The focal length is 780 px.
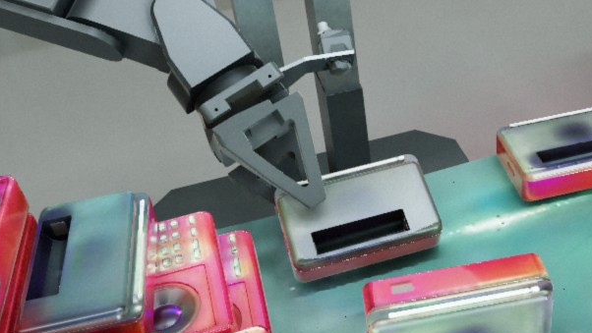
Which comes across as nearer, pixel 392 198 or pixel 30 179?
pixel 392 198

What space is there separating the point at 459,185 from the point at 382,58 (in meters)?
1.628

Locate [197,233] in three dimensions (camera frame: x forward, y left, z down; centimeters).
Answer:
(53.8, 6.6, 4.5)

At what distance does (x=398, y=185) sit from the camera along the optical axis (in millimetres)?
575

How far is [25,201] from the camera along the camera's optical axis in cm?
51.4

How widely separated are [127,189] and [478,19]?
115.5 cm

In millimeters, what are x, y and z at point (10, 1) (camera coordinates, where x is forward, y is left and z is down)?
(614, 216, -126)

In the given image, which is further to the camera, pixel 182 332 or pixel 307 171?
pixel 307 171

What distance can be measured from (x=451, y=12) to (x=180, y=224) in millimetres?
1985

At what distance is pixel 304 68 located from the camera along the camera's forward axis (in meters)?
0.616

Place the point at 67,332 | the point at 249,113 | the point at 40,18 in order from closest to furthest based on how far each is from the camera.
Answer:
1. the point at 67,332
2. the point at 249,113
3. the point at 40,18

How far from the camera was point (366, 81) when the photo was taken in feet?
7.026

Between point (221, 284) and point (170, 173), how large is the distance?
4.815 ft

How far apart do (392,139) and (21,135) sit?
3.743 feet

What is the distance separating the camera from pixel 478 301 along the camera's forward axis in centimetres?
44.9

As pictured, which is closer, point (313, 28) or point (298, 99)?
point (298, 99)

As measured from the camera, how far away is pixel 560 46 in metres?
2.137

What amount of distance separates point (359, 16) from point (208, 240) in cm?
199.7

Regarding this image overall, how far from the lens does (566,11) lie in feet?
7.502

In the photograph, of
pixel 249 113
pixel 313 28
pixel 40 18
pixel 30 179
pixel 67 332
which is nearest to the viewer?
pixel 67 332

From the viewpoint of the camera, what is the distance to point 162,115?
215.3cm

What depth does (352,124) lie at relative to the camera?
105.9cm

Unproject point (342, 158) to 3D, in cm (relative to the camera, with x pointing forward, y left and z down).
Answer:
(109.1, -6.6, -1.1)
